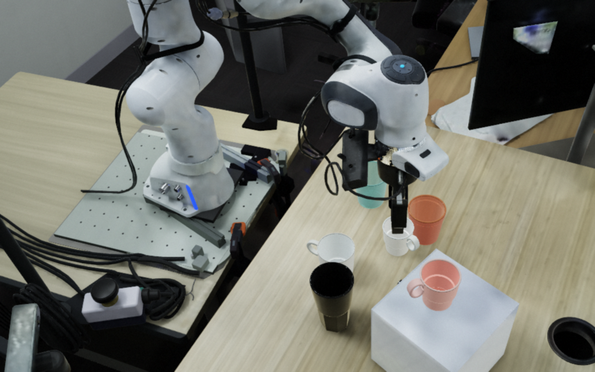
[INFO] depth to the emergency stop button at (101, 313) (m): 1.2
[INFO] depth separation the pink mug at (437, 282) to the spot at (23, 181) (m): 0.7
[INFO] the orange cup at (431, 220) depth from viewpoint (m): 1.3
